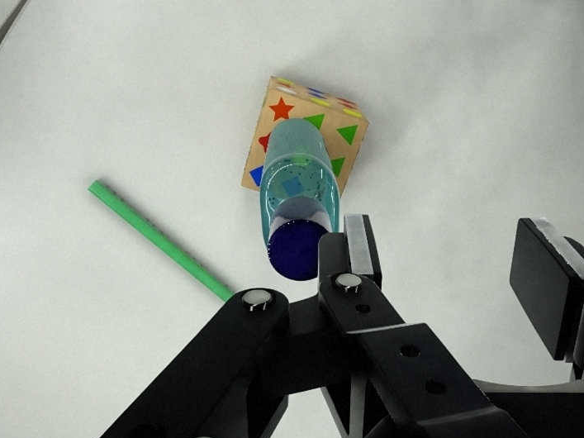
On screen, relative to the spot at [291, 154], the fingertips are lower.
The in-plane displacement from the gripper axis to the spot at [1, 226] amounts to 23.0cm to the left and 7.3cm down.
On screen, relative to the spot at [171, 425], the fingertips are higher.
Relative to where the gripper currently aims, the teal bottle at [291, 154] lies 4.4cm to the left and 1.0cm up.
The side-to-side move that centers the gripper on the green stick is 14.2cm to the left.
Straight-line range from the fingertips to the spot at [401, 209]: 20.9cm.
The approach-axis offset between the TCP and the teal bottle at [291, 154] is 6.3cm.
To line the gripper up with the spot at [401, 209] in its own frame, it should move 2.0cm to the right and 6.7cm down.
